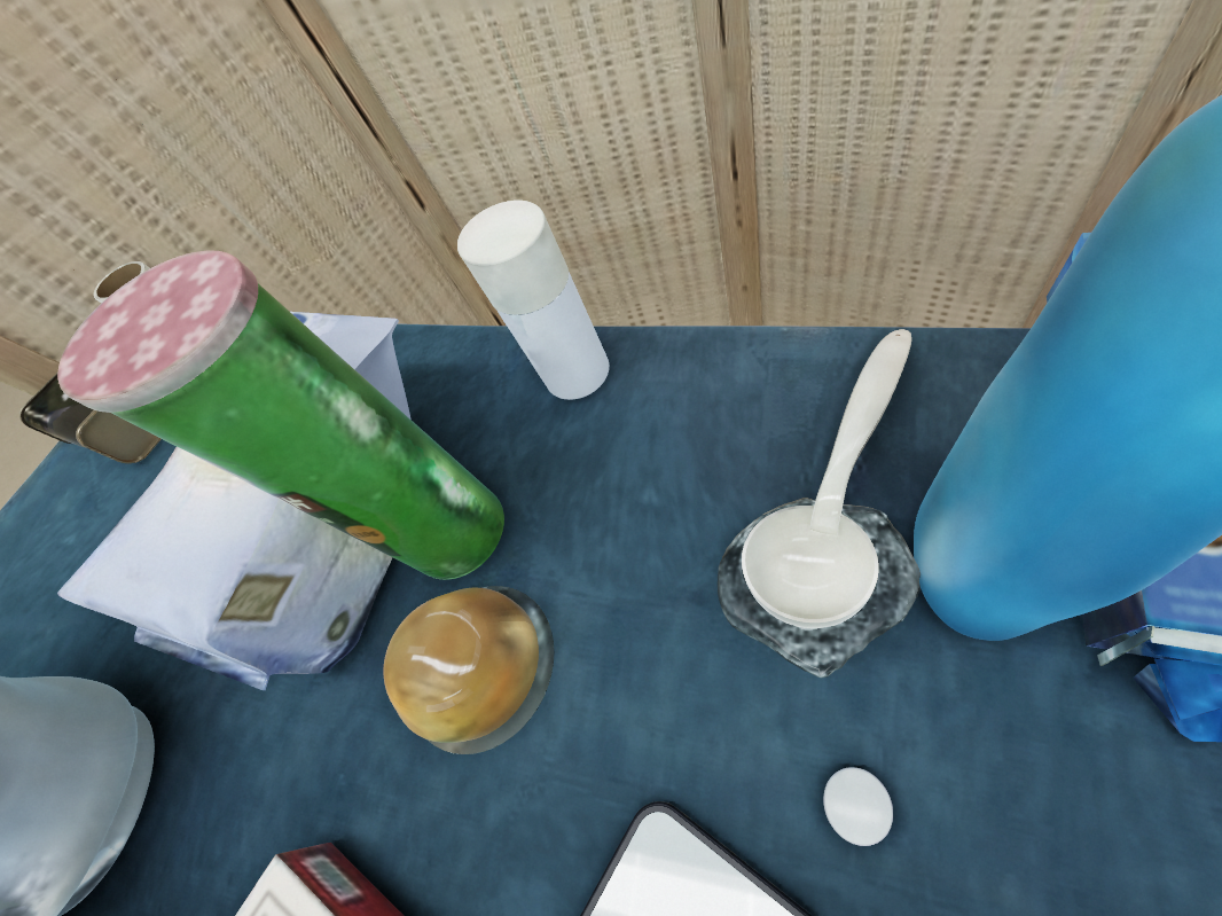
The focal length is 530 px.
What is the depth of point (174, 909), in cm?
28.4
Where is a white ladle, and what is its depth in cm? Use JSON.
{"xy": [863, 577], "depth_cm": 27.6}
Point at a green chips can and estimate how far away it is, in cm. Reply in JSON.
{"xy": [330, 460], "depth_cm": 23.1}
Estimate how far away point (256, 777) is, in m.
0.310
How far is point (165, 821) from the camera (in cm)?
30.8
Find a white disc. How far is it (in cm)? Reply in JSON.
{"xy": [869, 819], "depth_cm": 23.4}
